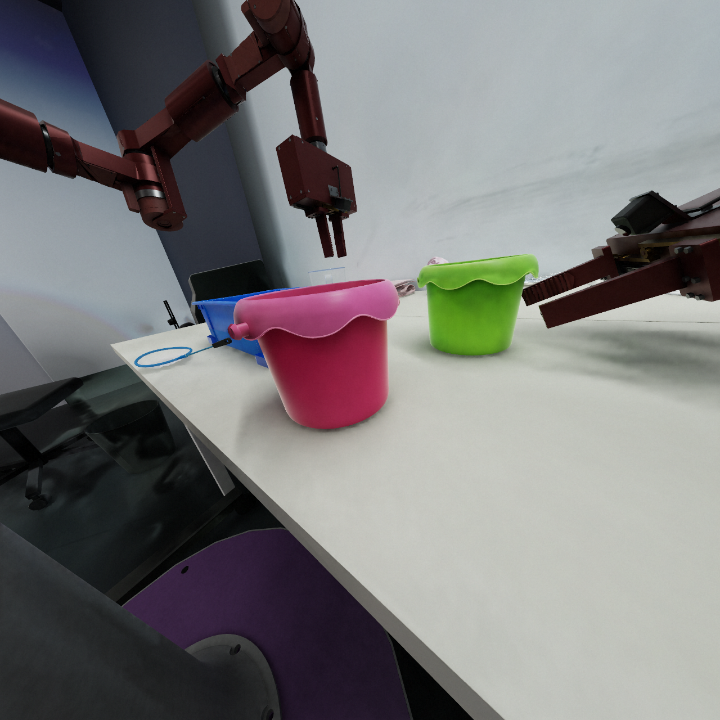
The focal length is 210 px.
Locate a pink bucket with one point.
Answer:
(309,340)

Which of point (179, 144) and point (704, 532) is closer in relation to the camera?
point (704, 532)

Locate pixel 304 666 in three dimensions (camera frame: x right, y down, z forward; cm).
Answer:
(-7.8, 43.1, 30.0)

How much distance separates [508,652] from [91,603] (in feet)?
0.89

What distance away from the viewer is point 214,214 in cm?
149.8

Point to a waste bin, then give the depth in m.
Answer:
[133,445], 1.034 m

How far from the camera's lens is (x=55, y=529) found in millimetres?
875

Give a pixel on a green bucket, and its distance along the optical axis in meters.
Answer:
(484, 319), 0.218 meters

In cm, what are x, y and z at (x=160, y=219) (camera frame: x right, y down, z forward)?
(-40.4, -28.4, 43.1)

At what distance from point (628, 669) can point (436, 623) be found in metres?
0.05

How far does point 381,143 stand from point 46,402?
184.0 cm

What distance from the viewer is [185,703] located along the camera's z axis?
191 mm

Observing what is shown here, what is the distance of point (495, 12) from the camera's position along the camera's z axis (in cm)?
49.1

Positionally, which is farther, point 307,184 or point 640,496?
point 307,184

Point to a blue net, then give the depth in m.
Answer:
[161,358], 0.370 m

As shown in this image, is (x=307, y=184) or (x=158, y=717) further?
(x=307, y=184)

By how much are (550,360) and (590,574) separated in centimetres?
19.0

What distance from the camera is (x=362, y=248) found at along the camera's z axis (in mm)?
917

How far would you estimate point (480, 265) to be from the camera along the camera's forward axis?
194mm

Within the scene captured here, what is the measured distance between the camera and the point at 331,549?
0.09 meters

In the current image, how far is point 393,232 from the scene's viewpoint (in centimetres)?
81.5
